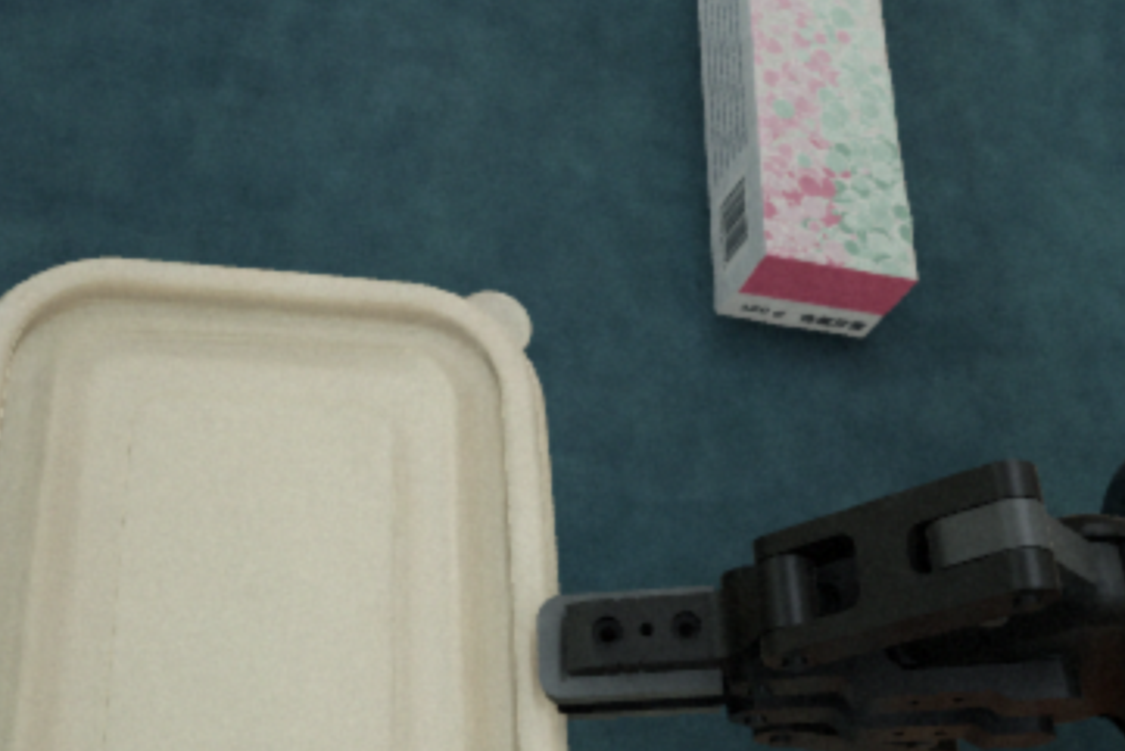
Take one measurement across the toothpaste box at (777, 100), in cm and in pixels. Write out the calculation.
Physical span ~ 7.1 cm
Endpoints: (704, 105), (890, 94)
Span in pixels = sqrt((890 - 704)**2 + (105 - 94)**2) = 186 px
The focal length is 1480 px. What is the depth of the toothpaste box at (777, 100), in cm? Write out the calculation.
Depth = focal length * physical span / span in pixels = 1480 * 7.1 / 186 = 56.5 cm
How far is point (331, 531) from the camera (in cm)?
31.3
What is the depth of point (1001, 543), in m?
0.26
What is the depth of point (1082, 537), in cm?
27.8
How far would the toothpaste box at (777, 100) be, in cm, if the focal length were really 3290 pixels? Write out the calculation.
Depth = focal length * physical span / span in pixels = 3290 * 7.1 / 186 = 125.6 cm
